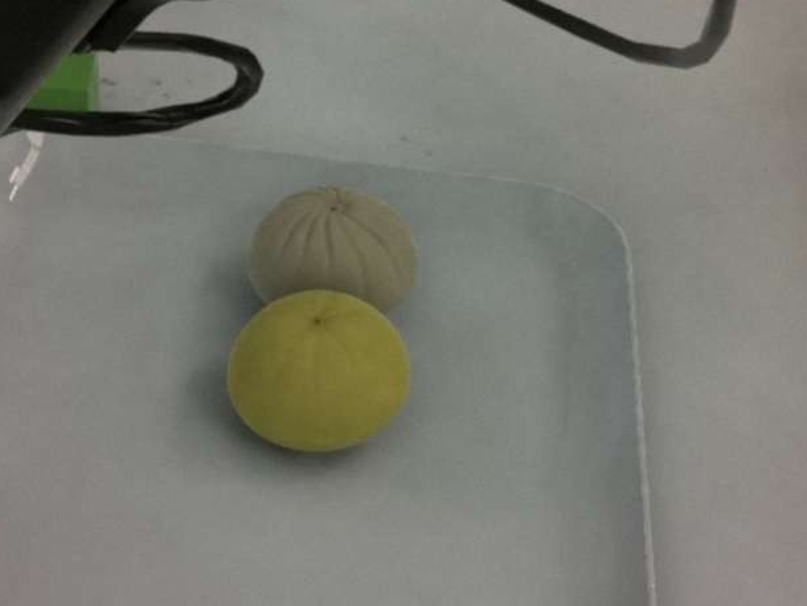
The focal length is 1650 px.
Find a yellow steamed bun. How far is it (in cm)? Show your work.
Location: (312, 367)
Edges: (227, 370), (409, 370)
Size in the image = 409 - 227 = 182 px
Physical size ~ 5.3 cm
Depth = focal length * physical size / size in the image = 1650 * 5.3 / 182 = 48.0 cm
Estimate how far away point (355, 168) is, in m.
0.58
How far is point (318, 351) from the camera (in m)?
0.47
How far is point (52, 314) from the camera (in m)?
0.53
